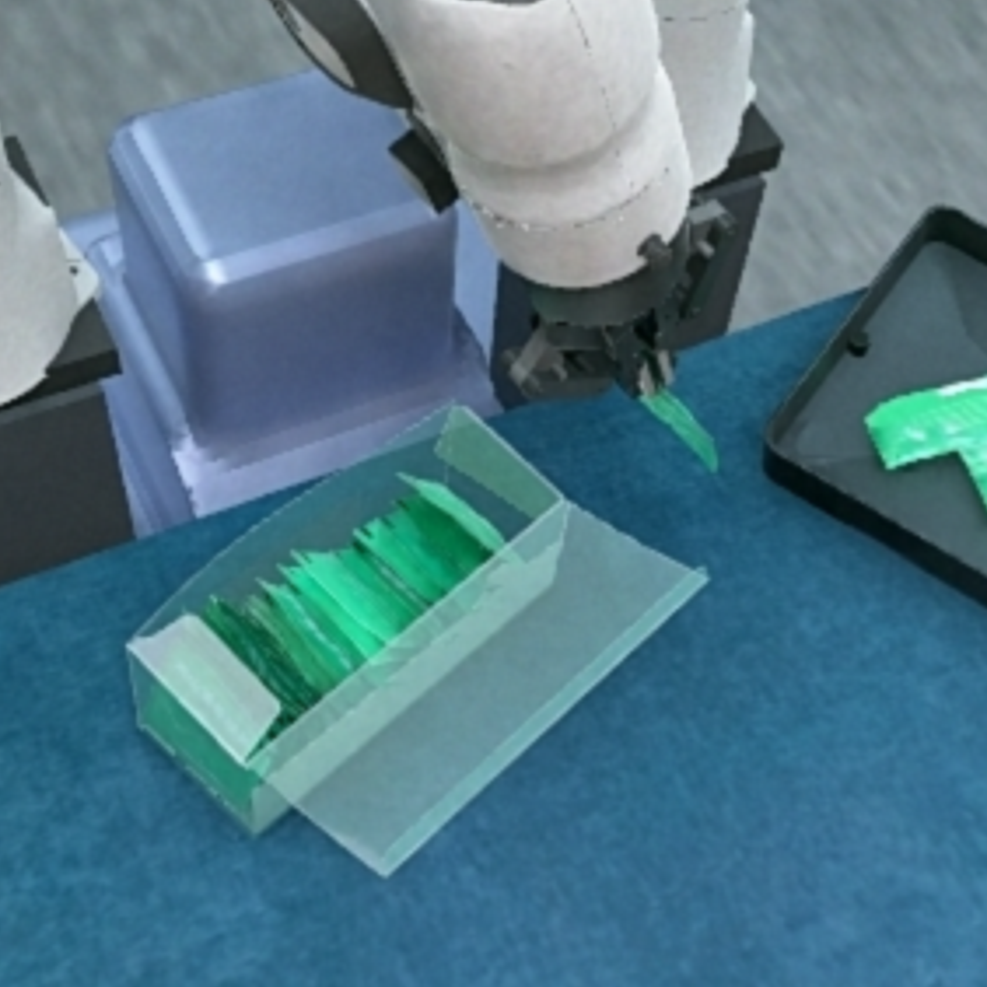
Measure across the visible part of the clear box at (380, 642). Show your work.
Real span ~ 25.8 cm
Edges: (210, 801), (552, 484)
Span in the image = sqrt((552 - 210)**2 + (801 - 484)**2) = 466 px
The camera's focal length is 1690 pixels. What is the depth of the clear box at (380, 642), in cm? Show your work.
Distance from the camera = focal length * real span / span in the image = 1690 * 25.8 / 466 = 93.6 cm
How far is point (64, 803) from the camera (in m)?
0.923
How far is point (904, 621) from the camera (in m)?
1.050
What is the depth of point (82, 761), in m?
0.937
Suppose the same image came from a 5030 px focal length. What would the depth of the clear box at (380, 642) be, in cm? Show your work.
Distance from the camera = focal length * real span / span in the image = 5030 * 25.8 / 466 = 278.5 cm
